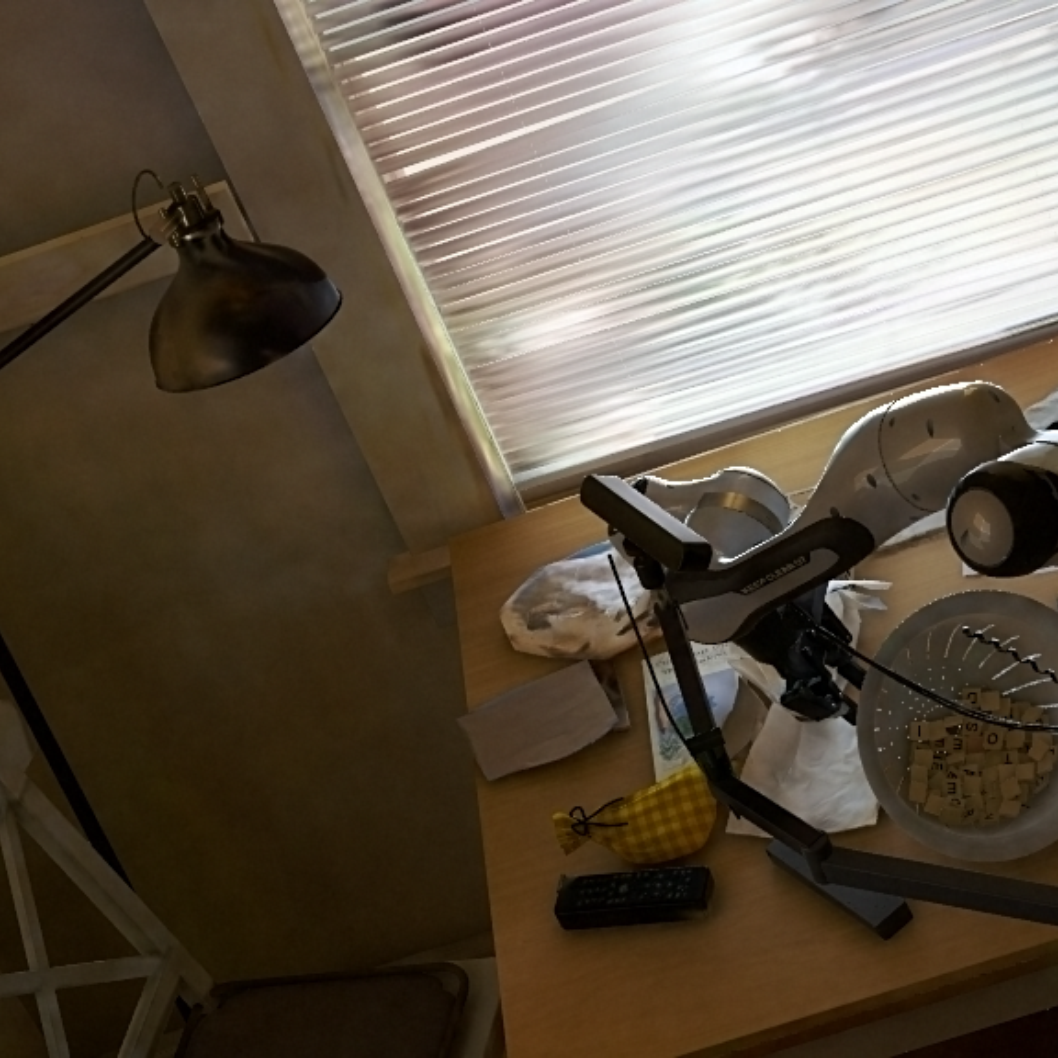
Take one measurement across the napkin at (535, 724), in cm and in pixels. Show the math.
Real span ≈ 16.0 cm
Edges: (473, 755), (604, 690)
Apparent span = √((604 − 473)² + (755 − 690)²) = 146 px
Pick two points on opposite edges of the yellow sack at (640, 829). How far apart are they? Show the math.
Real span ≈ 7.6 cm
Edges: (628, 795), (652, 862)
Apparent span = √((652 − 628)² + (862 − 795)²) = 71 px
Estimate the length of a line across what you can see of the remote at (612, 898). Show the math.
Real span ≈ 16.7 cm
Edges: (554, 903), (714, 892)
Apparent span = √((714 − 554)² + (903 − 892)²) = 160 px
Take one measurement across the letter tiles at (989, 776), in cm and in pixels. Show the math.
Real span ≈ 14.0 cm
Edges: (909, 758), (1043, 788)
Apparent span = √((1043 − 909)² + (788 − 758)²) = 137 px
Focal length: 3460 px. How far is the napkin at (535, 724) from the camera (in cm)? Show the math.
Depth = focal length × real span ÷ apparent span = 3460 × 16.0 ÷ 146 = 379.2 cm
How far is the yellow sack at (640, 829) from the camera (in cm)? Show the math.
Depth = focal length × real span ÷ apparent span = 3460 × 7.6 ÷ 71 = 370.4 cm
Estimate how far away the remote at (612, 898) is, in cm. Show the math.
Depth = focal length × real span ÷ apparent span = 3460 × 16.7 ÷ 160 = 361.1 cm
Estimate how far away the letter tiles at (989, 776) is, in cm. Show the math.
Depth = focal length × real span ÷ apparent span = 3460 × 14.0 ÷ 137 = 353.6 cm
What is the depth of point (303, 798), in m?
4.392
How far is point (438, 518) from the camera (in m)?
4.125
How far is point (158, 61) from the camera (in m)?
3.708
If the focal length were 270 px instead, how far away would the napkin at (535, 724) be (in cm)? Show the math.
Depth = focal length × real span ÷ apparent span = 270 × 16.0 ÷ 146 = 29.6 cm
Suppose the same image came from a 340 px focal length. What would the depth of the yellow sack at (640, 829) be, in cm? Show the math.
Depth = focal length × real span ÷ apparent span = 340 × 7.6 ÷ 71 = 36.4 cm
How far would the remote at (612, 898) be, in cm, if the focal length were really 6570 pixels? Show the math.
Depth = focal length × real span ÷ apparent span = 6570 × 16.7 ÷ 160 = 685.7 cm
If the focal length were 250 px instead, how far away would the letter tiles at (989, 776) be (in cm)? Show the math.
Depth = focal length × real span ÷ apparent span = 250 × 14.0 ÷ 137 = 25.5 cm
